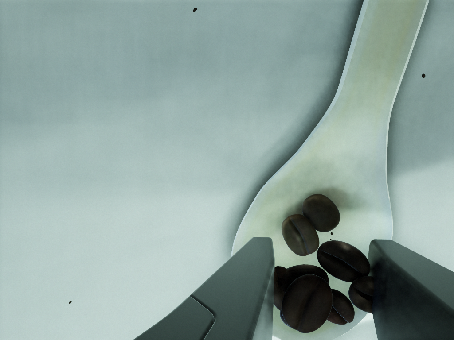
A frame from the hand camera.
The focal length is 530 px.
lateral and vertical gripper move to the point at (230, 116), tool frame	left: 1.9 centimetres, up: 2.5 centimetres
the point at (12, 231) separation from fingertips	7.9 centimetres
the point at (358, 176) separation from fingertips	2.4 centimetres
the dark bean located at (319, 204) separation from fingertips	1.7 centimetres
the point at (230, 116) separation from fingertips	4.1 centimetres
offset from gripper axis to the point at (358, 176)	right: 1.1 centimetres, up: 1.3 centimetres
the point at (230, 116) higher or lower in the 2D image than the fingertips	higher
